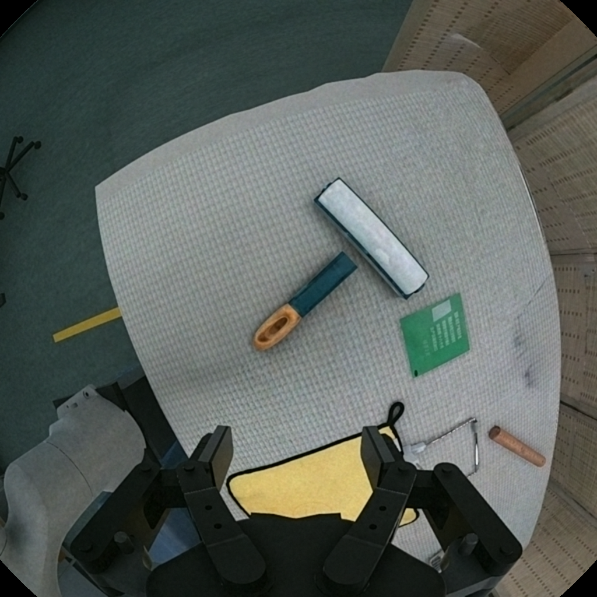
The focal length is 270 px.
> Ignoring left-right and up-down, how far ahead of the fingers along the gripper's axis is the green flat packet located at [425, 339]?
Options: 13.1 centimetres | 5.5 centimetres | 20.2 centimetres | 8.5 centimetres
20.2 centimetres
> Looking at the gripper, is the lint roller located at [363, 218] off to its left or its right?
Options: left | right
right
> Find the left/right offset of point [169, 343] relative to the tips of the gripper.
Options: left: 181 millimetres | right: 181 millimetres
left: 181 millimetres
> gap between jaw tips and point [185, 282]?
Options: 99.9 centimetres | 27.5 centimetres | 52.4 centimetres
27.5 centimetres
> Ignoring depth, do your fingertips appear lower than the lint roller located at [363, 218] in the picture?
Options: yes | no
yes
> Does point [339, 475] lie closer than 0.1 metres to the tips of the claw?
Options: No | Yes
No
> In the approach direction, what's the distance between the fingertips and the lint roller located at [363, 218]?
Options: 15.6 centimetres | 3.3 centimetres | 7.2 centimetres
15.6 centimetres
